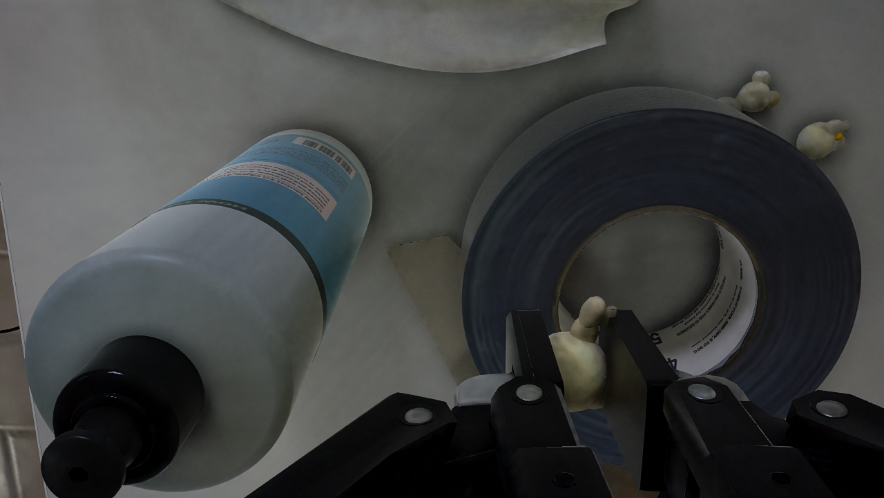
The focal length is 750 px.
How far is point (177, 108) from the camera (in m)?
0.326
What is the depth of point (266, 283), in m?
0.175
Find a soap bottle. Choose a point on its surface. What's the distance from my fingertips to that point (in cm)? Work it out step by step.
Where the fingertips would meet: at (564, 350), depth ≈ 16.8 cm
Soap bottle: at (294, 252), depth ≈ 20.1 cm
Forward = object depth - fingertip depth = 20.1 - 16.8 = 3.3 cm
Right of the fingertips ≈ -6.7 cm
Down from the fingertips ≈ -2.2 cm
Straight-line distance = sqrt(forward^2 + right^2 + down^2) = sqrt(3.3^2 + (-6.7)^2 + (-2.2)^2) = 7.8 cm
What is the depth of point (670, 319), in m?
0.353
